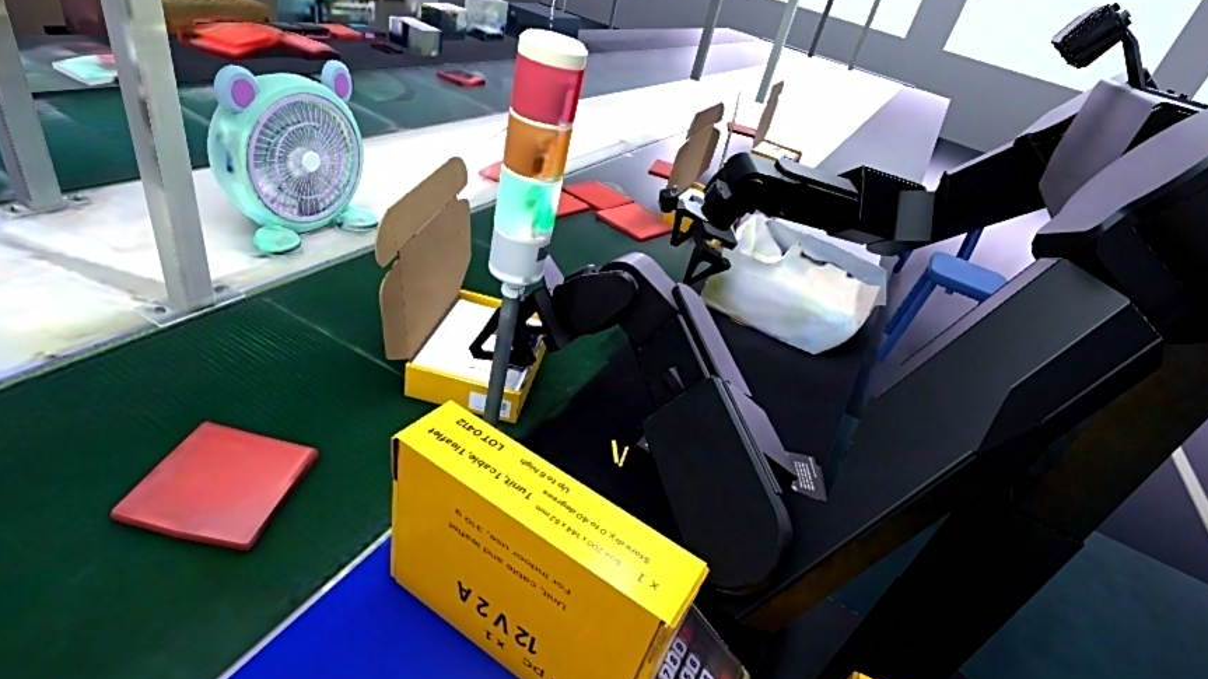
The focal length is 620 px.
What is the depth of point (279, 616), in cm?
52.4
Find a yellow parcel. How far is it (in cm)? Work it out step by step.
Position in the image: (529, 549)
Endpoints: (393, 486), (663, 659)
Size in the image = sqrt((663 - 393)**2 + (659 - 486)**2) = 321 px
Actual size ~ 20.1 cm
Depth = focal length * actual size / size in the image = 620 * 20.1 / 321 = 38.8 cm
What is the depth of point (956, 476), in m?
0.400
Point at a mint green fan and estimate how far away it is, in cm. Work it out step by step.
Position in the image: (282, 123)
Endpoints: (271, 74), (302, 233)
Size in the image = sqrt((302 - 271)**2 + (233 - 74)**2) = 162 px
Actual size ~ 23.6 cm
Depth = focal length * actual size / size in the image = 620 * 23.6 / 162 = 90.3 cm
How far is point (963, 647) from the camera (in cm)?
78.0
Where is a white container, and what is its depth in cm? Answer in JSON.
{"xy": [808, 308], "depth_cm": 107.7}
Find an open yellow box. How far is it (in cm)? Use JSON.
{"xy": [423, 305], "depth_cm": 77.1}
